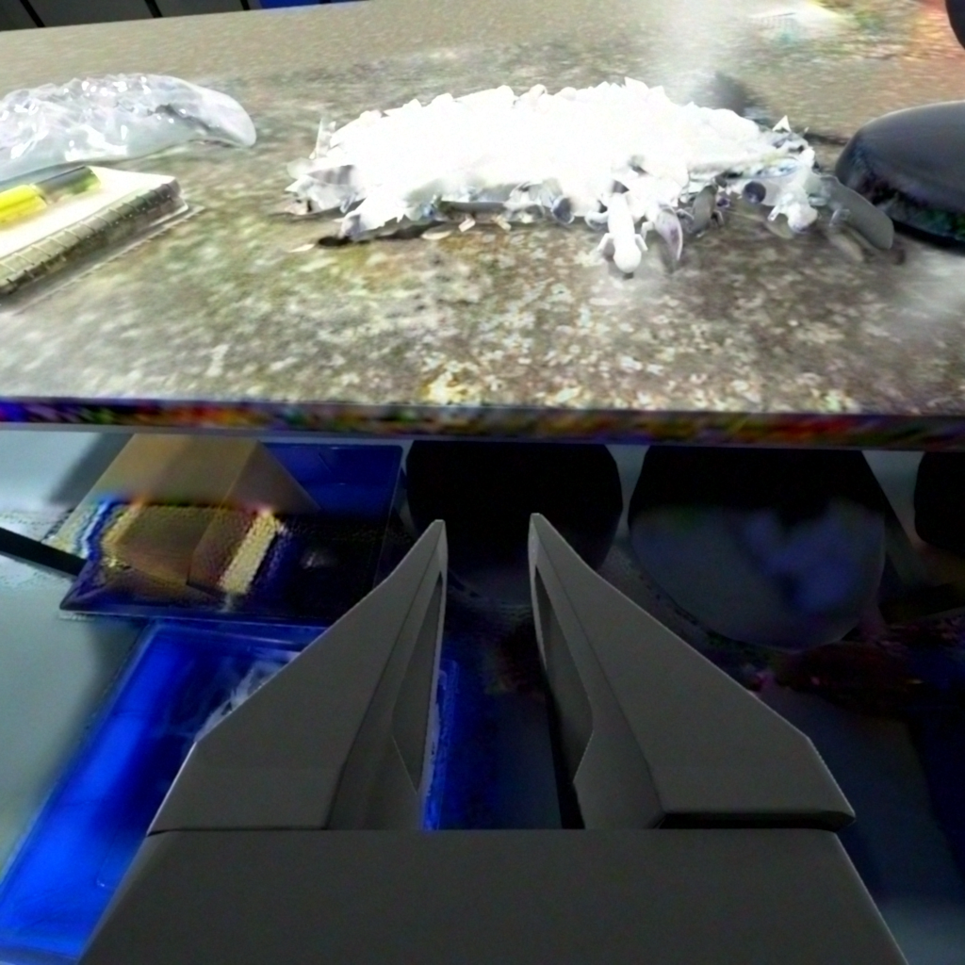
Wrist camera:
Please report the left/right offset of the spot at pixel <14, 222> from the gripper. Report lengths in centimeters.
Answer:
The left/right gap between the gripper fingers and the spot at pixel <14, 222> measures 32.4cm left.
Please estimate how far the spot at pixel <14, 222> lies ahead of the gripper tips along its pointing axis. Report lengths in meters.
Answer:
In the gripper's forward direction, the gap from the tips to the spot at pixel <14, 222> measures 0.231m.
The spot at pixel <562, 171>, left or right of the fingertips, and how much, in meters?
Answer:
The TCP must translate sideways to align with the spot at pixel <562, 171>, by 0.053m right.
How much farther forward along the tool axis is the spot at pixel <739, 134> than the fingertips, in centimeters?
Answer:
Looking down the gripper's axis, the fingertips are behind the spot at pixel <739, 134> by 26.0cm.
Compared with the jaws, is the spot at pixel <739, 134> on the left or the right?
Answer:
Aligning the TCP with the spot at pixel <739, 134> requires a shift to the right.
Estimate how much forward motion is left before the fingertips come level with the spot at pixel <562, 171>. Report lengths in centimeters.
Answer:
In the pointing direction, the distance still to close between the jaws and the spot at pixel <562, 171> is 24.9cm.
